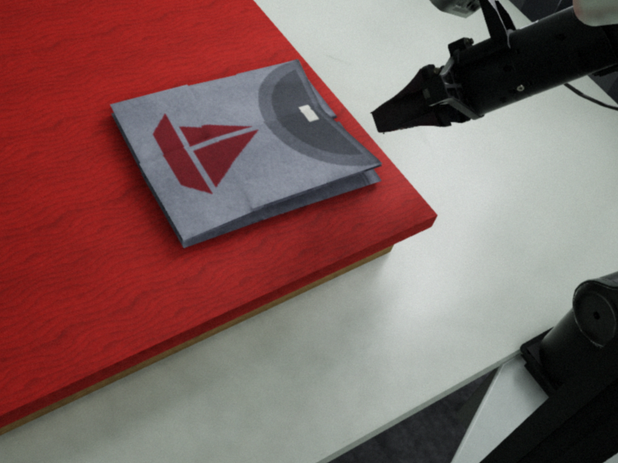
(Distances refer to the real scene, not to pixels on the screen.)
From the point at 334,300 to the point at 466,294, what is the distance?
0.145 metres

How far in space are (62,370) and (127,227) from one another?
145 millimetres

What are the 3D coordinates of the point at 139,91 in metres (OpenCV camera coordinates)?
(-0.175, -0.145, 0.752)

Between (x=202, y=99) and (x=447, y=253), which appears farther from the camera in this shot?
(x=447, y=253)

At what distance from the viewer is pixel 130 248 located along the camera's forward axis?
63.6cm

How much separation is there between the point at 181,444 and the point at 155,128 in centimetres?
29.6

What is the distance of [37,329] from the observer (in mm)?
575

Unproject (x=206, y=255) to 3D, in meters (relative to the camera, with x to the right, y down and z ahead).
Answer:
(-0.092, 0.022, 0.645)

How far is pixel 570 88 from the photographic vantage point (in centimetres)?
73.4

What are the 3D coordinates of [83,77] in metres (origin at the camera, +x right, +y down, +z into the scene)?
(-0.231, -0.158, 0.749)

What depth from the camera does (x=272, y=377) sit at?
67.0cm

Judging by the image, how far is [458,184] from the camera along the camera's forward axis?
2.824ft

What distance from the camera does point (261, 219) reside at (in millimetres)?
671

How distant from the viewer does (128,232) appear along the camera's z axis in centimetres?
64.5

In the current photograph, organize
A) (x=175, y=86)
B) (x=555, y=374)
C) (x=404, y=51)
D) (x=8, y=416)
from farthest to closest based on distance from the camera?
(x=404, y=51)
(x=175, y=86)
(x=555, y=374)
(x=8, y=416)

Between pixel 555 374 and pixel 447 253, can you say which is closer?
pixel 555 374

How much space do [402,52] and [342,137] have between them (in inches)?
12.60

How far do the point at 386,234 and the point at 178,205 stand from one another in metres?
0.199

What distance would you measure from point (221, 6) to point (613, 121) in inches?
21.51

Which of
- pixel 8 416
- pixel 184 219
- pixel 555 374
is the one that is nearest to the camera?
pixel 8 416

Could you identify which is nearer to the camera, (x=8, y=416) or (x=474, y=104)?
(x=8, y=416)

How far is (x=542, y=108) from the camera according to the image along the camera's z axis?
0.973 metres

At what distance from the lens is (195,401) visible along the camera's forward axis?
64.3cm
